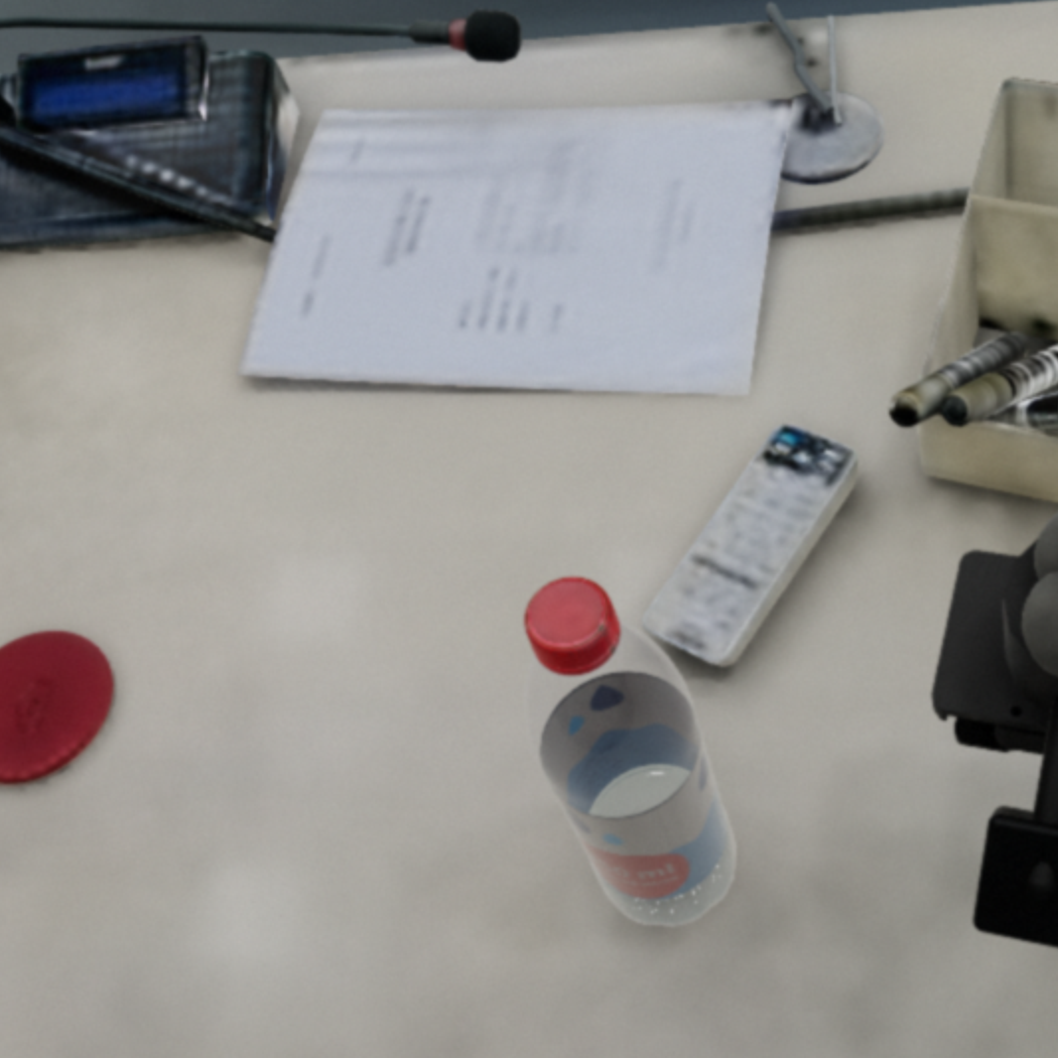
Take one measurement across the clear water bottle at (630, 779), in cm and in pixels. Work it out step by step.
Actual size ~ 6.2 cm
Opposite edges: (563, 812), (704, 745)
Apparent size = sqrt((704 - 563)**2 + (812 - 745)**2) = 156 px
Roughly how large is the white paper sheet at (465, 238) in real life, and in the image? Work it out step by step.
Actual size ~ 29.5 cm
Opposite edges: (276, 233), (768, 247)
Apparent size = sqrt((768 - 276)**2 + (247 - 233)**2) = 492 px
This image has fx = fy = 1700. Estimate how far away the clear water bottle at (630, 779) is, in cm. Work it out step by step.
Distance from the camera = focal length * actual size / apparent size = 1700 * 6.2 / 156 = 67.6 cm
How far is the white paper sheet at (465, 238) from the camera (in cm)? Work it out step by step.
Distance from the camera = focal length * actual size / apparent size = 1700 * 29.5 / 492 = 101.9 cm
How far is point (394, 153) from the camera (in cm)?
103.8
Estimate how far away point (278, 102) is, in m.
1.06
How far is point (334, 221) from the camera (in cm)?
101.1
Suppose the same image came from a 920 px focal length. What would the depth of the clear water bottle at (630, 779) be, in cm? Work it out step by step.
Distance from the camera = focal length * actual size / apparent size = 920 * 6.2 / 156 = 36.6 cm
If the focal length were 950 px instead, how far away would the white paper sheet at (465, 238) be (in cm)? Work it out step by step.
Distance from the camera = focal length * actual size / apparent size = 950 * 29.5 / 492 = 57.0 cm
